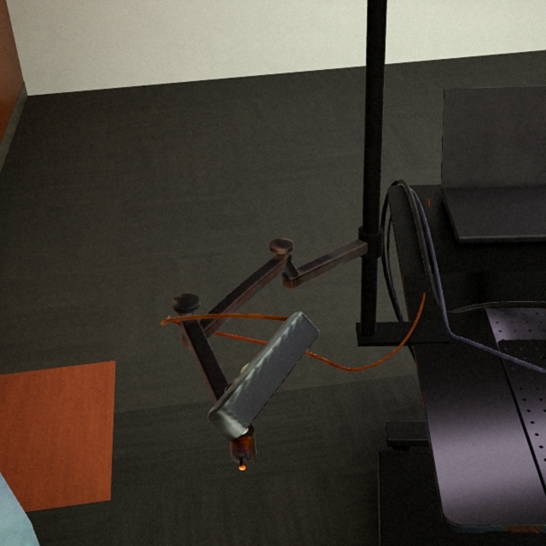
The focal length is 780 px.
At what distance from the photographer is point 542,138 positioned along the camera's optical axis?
1.788m

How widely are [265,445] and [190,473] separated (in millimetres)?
231

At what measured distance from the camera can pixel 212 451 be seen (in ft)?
7.391

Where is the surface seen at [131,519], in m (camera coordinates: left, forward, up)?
(0.372, 2.058, -0.649)

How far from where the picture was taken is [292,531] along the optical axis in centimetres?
200.4

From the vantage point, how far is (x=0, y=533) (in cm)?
152.0

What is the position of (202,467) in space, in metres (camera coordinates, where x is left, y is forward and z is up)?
(0.198, 2.201, -0.549)

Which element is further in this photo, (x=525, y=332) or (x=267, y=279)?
(x=525, y=332)

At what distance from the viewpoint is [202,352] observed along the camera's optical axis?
95.5 cm

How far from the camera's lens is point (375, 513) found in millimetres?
2041

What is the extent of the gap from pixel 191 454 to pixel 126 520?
277mm

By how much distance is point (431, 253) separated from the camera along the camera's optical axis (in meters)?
1.620

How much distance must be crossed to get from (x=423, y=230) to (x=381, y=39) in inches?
26.28

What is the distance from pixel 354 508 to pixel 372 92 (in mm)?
1273

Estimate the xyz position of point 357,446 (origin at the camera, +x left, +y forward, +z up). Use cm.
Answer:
(-24.2, 224.6, -49.9)

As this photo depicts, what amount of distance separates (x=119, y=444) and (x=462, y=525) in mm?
1446

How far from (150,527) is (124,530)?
66 mm

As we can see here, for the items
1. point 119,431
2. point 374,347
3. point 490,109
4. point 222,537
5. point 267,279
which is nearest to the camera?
point 267,279

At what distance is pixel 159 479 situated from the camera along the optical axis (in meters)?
2.170

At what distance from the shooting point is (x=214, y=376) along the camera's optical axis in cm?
91.6

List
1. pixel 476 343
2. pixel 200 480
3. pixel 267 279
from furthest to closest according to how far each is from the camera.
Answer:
pixel 200 480
pixel 476 343
pixel 267 279

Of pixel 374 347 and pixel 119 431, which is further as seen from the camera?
pixel 374 347
